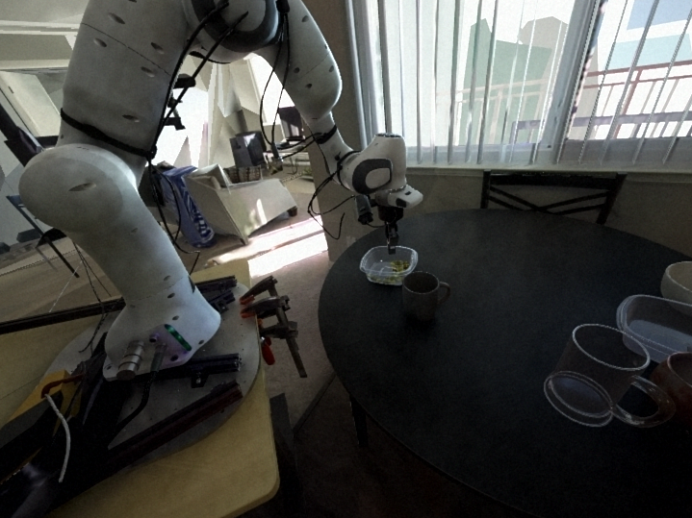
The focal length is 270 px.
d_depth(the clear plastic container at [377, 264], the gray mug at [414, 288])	20.9 cm
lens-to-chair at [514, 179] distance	118.8 cm
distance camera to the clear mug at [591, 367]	41.4 cm
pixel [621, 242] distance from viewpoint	87.3 cm
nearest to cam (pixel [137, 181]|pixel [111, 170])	pixel [111, 170]
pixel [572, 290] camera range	72.6 cm
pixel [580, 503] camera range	38.8 cm
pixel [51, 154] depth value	30.8 cm
